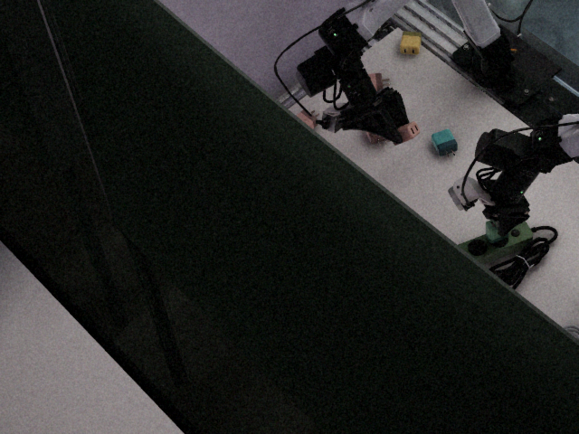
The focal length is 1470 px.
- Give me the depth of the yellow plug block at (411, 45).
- Seen from the camera, the yellow plug block at (411, 45) lies at a depth of 3.14 metres.
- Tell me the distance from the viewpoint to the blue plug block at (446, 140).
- From the viewpoint of this photo, the blue plug block at (446, 140) is 2.99 metres away.
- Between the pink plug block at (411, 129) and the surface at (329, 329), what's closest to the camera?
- The pink plug block at (411, 129) and the surface at (329, 329) differ in depth, and the closer of them is the surface at (329, 329).
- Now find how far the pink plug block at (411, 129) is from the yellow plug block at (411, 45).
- The pink plug block at (411, 129) lies at a distance from the yellow plug block at (411, 45) of about 0.39 metres.
